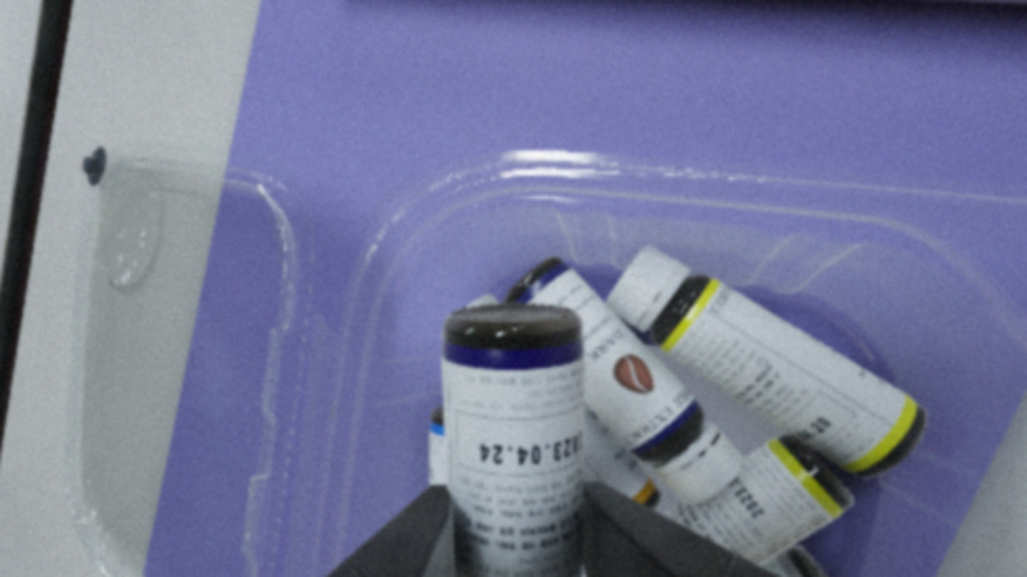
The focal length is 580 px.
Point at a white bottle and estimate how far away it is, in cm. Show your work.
Location: (494, 498)
Opposite edges: (451, 493), (583, 493)
Apparent size = 583 − 451 = 132 px
Real size ≈ 2.2 cm
Depth = focal length × real size ÷ apparent size = 580 × 2.2 ÷ 132 = 9.7 cm
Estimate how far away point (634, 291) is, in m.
0.156
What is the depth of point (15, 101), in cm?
26.9
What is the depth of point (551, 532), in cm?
9.2
